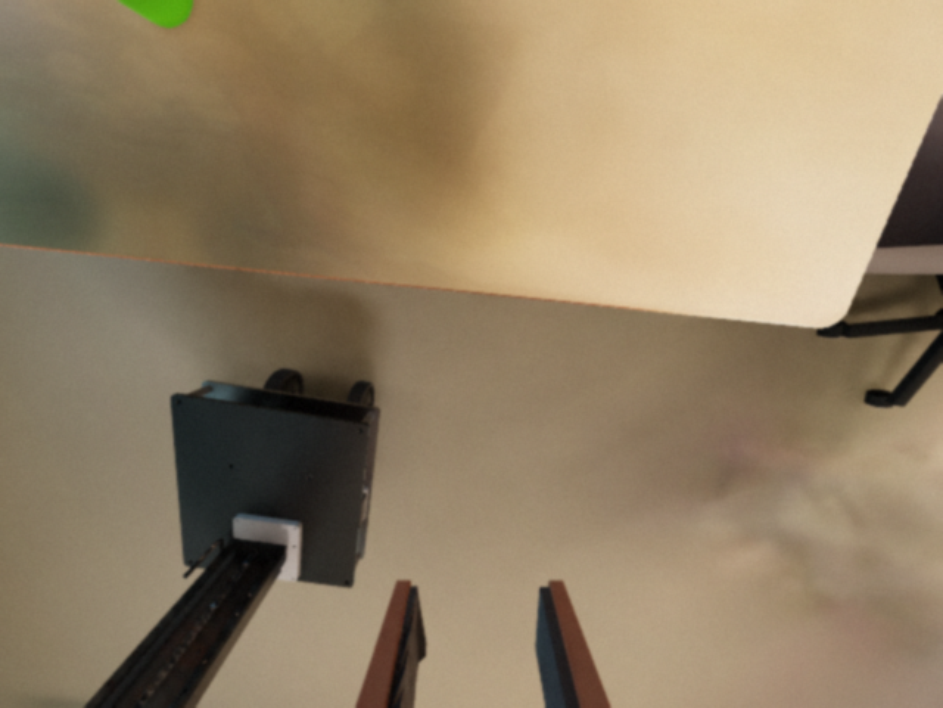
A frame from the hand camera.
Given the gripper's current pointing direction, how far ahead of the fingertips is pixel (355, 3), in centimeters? 27.2
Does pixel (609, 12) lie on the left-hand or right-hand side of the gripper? right
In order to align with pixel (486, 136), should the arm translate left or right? right
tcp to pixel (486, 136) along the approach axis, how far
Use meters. 0.273
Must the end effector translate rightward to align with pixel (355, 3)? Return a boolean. false
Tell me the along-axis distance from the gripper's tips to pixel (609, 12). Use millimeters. 273
